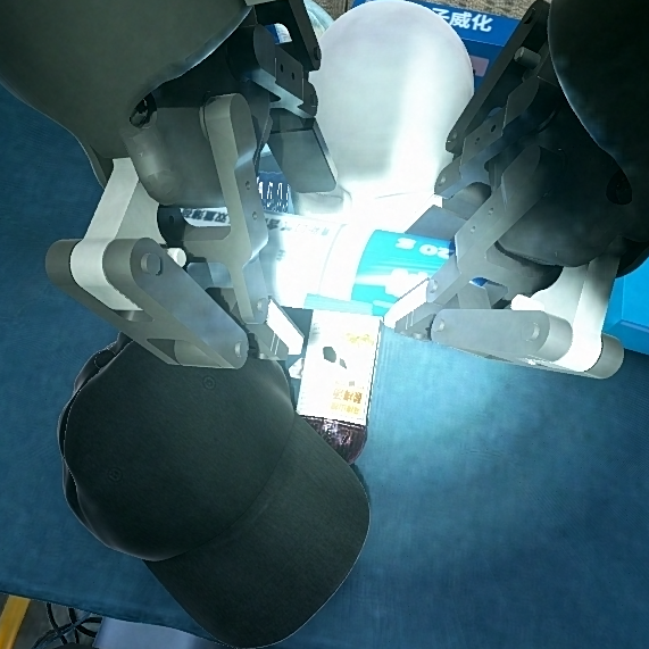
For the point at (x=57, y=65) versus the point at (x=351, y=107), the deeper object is the point at (x=351, y=107).
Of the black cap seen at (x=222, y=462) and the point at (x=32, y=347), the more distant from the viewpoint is the point at (x=32, y=347).
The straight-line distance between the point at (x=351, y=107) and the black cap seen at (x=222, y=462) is 24.7 centimetres.
